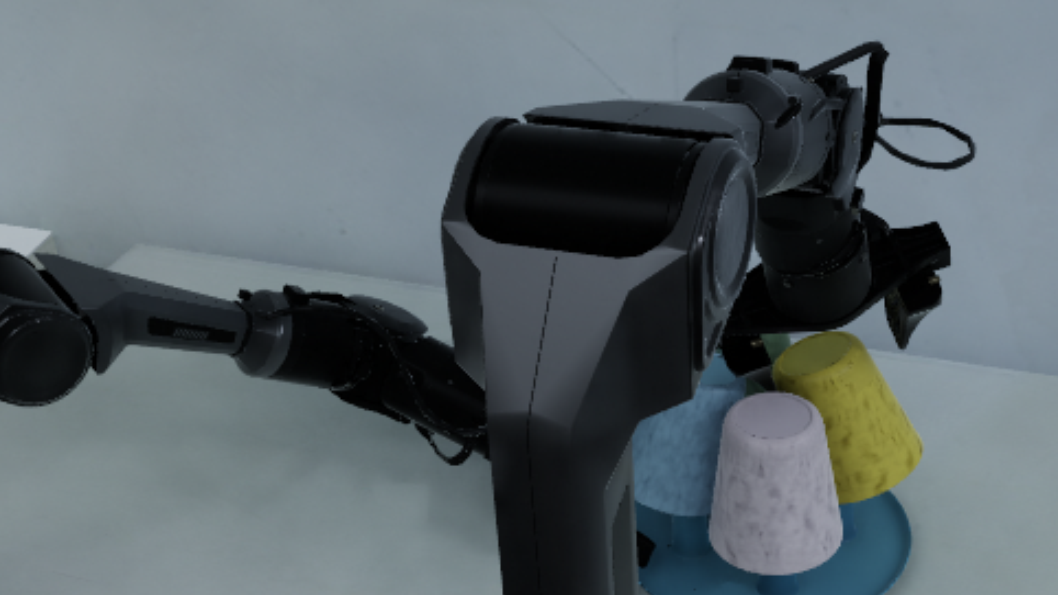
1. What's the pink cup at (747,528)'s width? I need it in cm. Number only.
6.7
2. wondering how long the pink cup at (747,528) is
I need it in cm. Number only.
10.6
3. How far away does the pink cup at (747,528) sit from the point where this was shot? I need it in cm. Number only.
95.5
